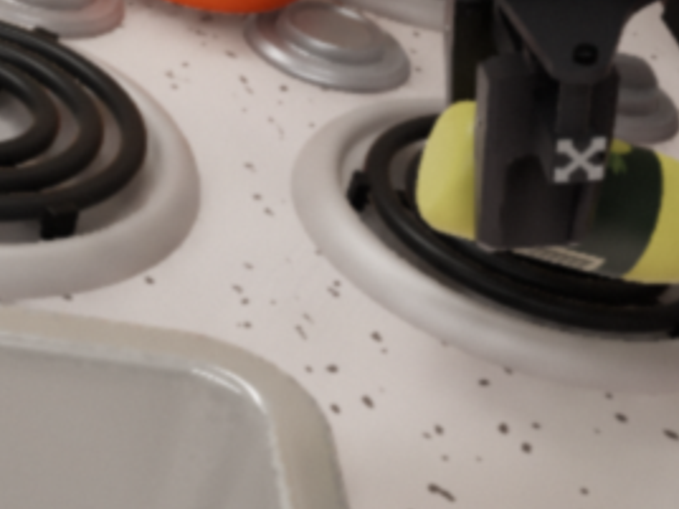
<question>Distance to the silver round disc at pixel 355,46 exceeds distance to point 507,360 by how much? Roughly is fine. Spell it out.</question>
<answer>twelve centimetres</answer>
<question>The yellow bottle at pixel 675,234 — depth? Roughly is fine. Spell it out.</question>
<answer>forty-five centimetres</answer>
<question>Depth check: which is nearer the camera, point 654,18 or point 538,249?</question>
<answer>point 538,249</answer>
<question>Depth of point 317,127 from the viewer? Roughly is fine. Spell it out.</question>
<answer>fifty-six centimetres</answer>
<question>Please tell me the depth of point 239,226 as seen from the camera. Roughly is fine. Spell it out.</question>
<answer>fifty centimetres</answer>
